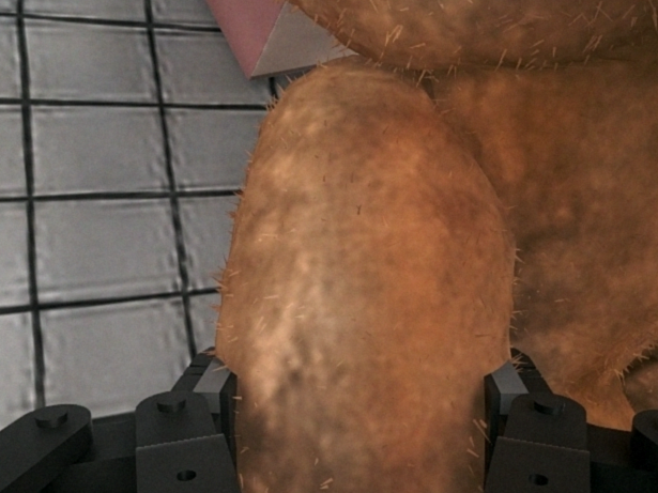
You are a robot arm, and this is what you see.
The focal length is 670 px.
[request] How far away does pixel (x=569, y=68) sit from the point where this was shot (centimeters)? Roughly is fine. Just the number.
[reply] 13
[request] Tell me which of pixel (x=380, y=31) and pixel (x=502, y=491) is more distant from the lens.
[reply] pixel (x=380, y=31)
[request] Does the camera see pixel (x=617, y=144) from a shorter distance than pixel (x=173, y=443)?
[reply] No.
[request] Which is farther from the spot the photo was taken from, pixel (x=255, y=460) or pixel (x=190, y=486)?
[reply] pixel (x=255, y=460)
[request] how far is it pixel (x=173, y=443) to pixel (x=502, y=491)
(Unit: centimeters) Roughly is fine. Just the number.
[reply] 4
